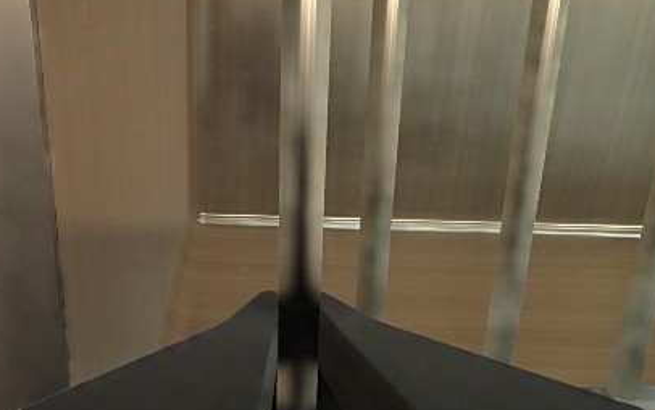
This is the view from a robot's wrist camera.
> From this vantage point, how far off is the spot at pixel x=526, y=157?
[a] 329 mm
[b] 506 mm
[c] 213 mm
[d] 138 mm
[d]
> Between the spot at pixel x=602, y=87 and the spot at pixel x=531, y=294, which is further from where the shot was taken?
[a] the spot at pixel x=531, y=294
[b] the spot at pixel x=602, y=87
[b]
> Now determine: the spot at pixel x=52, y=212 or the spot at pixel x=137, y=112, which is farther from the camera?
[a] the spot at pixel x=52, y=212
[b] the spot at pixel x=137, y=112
[b]
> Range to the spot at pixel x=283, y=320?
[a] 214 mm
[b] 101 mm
[b]
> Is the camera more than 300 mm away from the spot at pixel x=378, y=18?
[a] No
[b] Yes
[a]
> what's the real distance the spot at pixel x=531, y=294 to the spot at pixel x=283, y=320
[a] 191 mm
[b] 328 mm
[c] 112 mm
[a]
